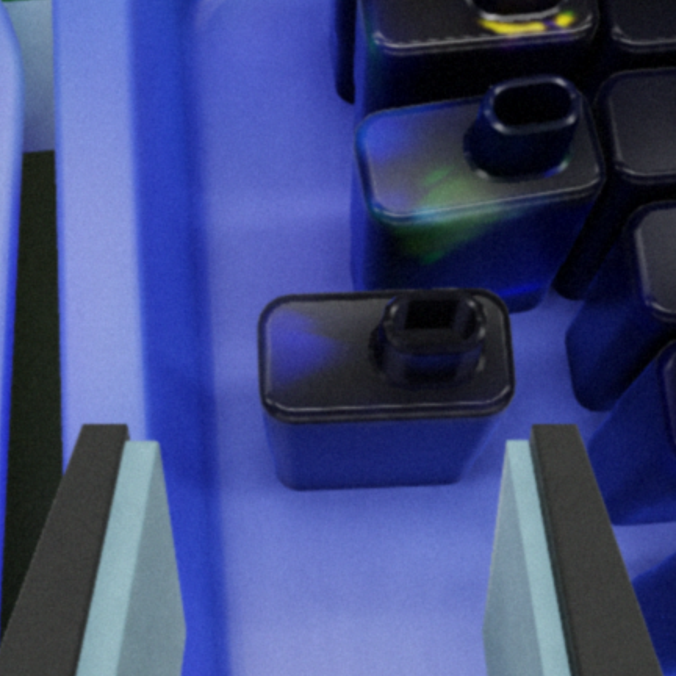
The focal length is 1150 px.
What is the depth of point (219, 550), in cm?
23.9
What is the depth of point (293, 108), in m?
0.267
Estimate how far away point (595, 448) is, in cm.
24.0
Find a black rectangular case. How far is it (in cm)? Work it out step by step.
Position in the image: (396, 352)
Edge pixels: (258, 394), (516, 383)
Size in the image = sqrt((516 - 258)^2 + (394 - 383)^2) = 258 px
Real size: about 4.3 cm
Distance = focal length * real size / size in the image = 1150 * 4.3 / 258 = 19.2 cm
